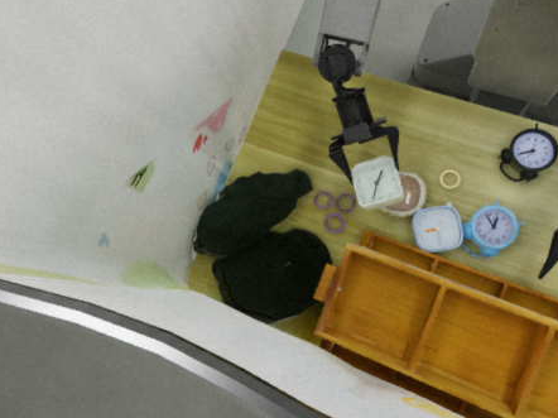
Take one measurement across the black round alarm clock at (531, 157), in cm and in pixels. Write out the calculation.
True span ≈ 8.4 cm
Opposite edges: (512, 140), (545, 170)
Apparent span = sqrt((545 - 512)^2 + (170 - 140)^2) = 45 px
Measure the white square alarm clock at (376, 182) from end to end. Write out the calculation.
True span ≈ 9.2 cm
Opposite edges: (370, 160), (383, 207)
Apparent span = sqrt((383 - 370)^2 + (207 - 160)^2) = 49 px
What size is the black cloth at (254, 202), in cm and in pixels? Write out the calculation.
True span ≈ 28.4 cm
Opposite edges: (193, 245), (301, 170)
Apparent span = sqrt((301 - 193)^2 + (245 - 170)^2) = 131 px
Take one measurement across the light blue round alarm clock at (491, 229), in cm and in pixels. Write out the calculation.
True span ≈ 11.1 cm
Opposite edges: (467, 252), (511, 212)
Apparent span = sqrt((511 - 467)^2 + (252 - 212)^2) = 59 px
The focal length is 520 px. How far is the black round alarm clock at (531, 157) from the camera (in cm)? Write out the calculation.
Depth = focal length * true span / apparent span = 520 * 8.4 / 45 = 97.1 cm
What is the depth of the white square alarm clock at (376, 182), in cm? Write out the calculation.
Depth = focal length * true span / apparent span = 520 * 9.2 / 49 = 97.6 cm
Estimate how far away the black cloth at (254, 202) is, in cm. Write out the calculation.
Depth = focal length * true span / apparent span = 520 * 28.4 / 131 = 112.7 cm
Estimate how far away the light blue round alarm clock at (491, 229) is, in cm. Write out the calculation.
Depth = focal length * true span / apparent span = 520 * 11.1 / 59 = 97.8 cm
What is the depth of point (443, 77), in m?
1.524
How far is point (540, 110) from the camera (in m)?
1.482
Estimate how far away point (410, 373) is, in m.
0.675
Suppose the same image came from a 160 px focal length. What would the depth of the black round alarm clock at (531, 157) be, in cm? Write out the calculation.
Depth = focal length * true span / apparent span = 160 * 8.4 / 45 = 29.9 cm
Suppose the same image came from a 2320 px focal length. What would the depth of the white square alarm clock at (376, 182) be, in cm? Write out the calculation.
Depth = focal length * true span / apparent span = 2320 * 9.2 / 49 = 435.6 cm
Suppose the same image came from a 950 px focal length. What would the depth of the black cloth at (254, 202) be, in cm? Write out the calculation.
Depth = focal length * true span / apparent span = 950 * 28.4 / 131 = 206.0 cm
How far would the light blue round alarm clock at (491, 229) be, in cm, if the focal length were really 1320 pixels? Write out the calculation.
Depth = focal length * true span / apparent span = 1320 * 11.1 / 59 = 248.3 cm
